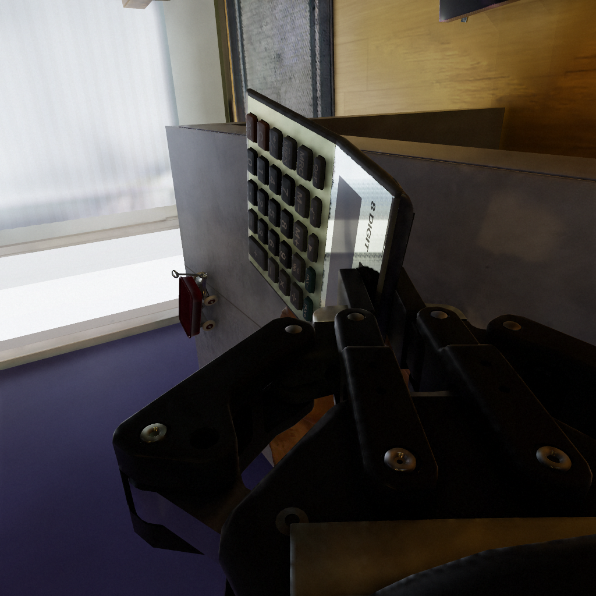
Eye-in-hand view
As the crow flies, the point at (352, 137) to the red toy wagon at (192, 287) is 32.0 centimetres.
As the crow flies, the point at (567, 450) to the point at (422, 91) is 126.7 centimetres.
The red toy wagon at (192, 287) has a depth from the camera of 63.3 centimetres.
As far as I can tell, the point at (567, 450) is 7.5 centimetres from the camera.
Looking through the camera, the point at (422, 91) is about 117.1 centimetres away.
The point at (352, 137) appears at a camera distance of 43.0 centimetres.
Relative to the camera, the point at (235, 193) is deeper than the point at (495, 371) by 42.1 centimetres.
